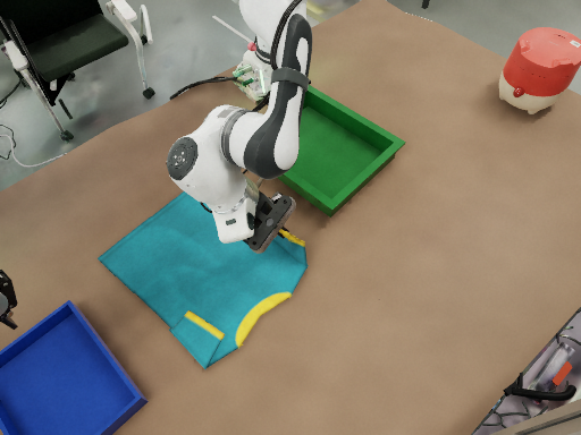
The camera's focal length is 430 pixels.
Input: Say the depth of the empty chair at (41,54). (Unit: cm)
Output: 193.3 cm
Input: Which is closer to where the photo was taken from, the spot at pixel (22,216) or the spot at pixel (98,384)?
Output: the spot at pixel (98,384)
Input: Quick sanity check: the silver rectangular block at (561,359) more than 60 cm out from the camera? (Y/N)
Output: Y
